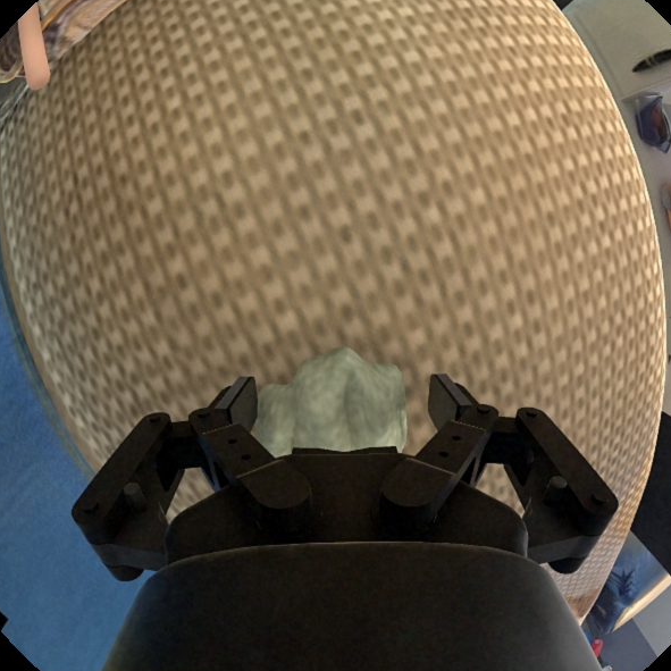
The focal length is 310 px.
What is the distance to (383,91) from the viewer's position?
12.5cm

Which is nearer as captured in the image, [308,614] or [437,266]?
[308,614]

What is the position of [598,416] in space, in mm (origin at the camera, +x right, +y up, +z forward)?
(196, -60, 168)

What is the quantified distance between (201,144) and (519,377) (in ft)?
0.722

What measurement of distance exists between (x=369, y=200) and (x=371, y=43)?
97 millimetres

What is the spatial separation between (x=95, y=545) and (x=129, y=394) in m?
0.133

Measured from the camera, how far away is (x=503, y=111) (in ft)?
0.409

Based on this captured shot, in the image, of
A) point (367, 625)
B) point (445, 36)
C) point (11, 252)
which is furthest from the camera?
point (11, 252)

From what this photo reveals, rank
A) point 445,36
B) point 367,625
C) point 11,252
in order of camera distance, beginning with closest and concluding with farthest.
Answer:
point 367,625 < point 445,36 < point 11,252

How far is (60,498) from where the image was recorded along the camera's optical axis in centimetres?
13.4

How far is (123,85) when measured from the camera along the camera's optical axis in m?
0.115

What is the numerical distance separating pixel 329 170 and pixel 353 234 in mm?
34

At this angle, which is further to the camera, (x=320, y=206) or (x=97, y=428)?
(x=97, y=428)

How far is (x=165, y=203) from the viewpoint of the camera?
13.7 centimetres

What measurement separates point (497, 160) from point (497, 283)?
6.8 cm

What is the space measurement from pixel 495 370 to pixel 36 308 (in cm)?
30.0

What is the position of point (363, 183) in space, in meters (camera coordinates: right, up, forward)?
(0.014, 0.074, 0.138)

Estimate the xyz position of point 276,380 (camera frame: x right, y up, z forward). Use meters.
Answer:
(-0.031, -0.024, 0.161)

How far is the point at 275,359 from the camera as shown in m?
0.158

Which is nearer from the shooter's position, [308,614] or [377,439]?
[308,614]

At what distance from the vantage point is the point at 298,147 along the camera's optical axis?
133mm

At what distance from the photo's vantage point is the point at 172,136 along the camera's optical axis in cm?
12.8

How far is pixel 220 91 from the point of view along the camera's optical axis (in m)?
0.122
